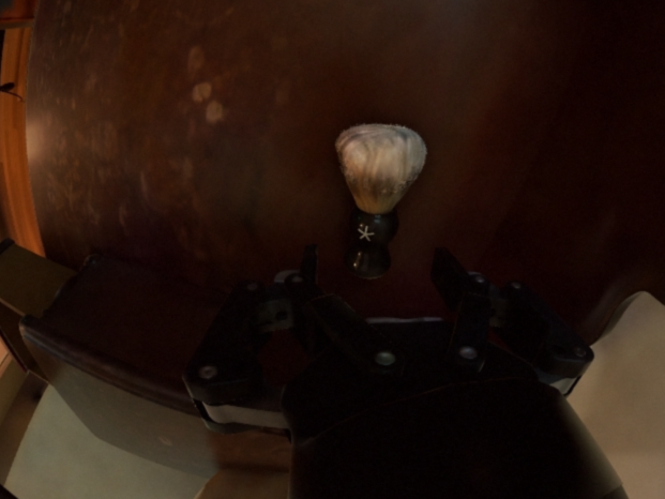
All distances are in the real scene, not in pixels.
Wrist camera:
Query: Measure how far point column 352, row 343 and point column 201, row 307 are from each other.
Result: around 18.7 centimeters
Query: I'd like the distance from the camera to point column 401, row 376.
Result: around 7.7 centimeters
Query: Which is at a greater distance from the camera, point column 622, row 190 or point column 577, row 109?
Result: point column 577, row 109
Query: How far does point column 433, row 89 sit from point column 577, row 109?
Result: around 11.3 centimeters
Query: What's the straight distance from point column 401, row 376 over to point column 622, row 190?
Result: around 16.6 centimeters
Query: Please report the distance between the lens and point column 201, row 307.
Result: around 22.5 centimeters
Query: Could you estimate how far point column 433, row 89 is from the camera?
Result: around 16.2 centimeters
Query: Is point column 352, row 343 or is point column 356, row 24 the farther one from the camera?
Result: point column 356, row 24
